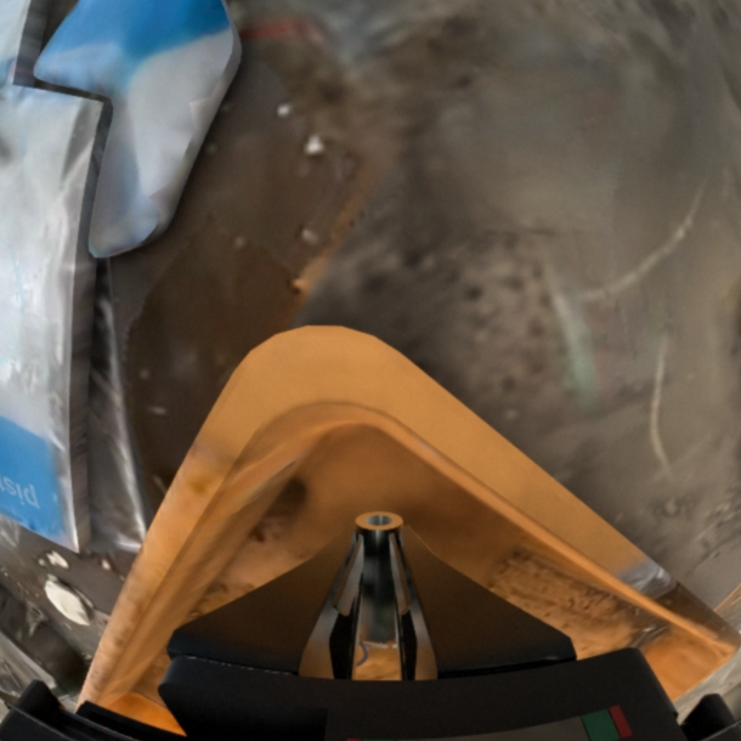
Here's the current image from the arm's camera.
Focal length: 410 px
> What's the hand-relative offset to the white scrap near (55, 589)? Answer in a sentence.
The move is 190 mm left, 81 mm down and 20 mm forward.
